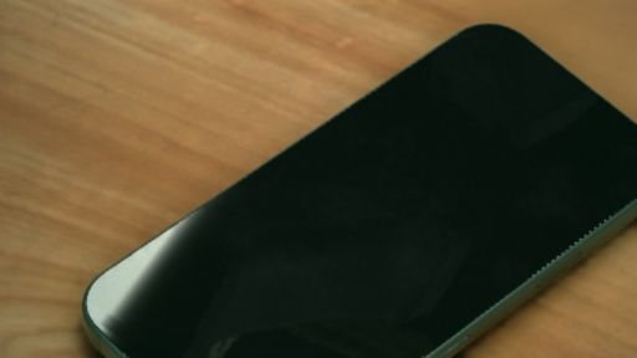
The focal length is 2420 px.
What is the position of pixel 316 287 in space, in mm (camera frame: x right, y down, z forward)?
(0, 26, 584)

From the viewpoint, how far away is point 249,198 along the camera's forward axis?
1.972ft

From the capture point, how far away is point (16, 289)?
0.594 m

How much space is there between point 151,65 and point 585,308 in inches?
5.30

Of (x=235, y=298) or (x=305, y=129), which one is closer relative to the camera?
(x=235, y=298)

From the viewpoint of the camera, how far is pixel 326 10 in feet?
2.145

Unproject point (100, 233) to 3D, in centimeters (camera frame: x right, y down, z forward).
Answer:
(-5.5, 1.4, 60.5)

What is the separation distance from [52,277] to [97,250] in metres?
0.014

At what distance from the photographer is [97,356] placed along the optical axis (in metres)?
0.582

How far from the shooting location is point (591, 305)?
59.4cm

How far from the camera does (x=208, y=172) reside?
61.8 centimetres

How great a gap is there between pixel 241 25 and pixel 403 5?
0.146 ft

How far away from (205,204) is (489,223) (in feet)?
0.231

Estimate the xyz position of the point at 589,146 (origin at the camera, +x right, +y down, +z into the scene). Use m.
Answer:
(0.069, -0.008, 0.615)

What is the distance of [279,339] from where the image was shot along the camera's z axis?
1.884 ft

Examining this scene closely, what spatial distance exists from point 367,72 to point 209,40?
43mm

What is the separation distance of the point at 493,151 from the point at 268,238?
0.209 ft

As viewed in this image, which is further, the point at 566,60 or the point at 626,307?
the point at 566,60

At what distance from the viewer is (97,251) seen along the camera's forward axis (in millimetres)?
601

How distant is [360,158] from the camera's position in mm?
610
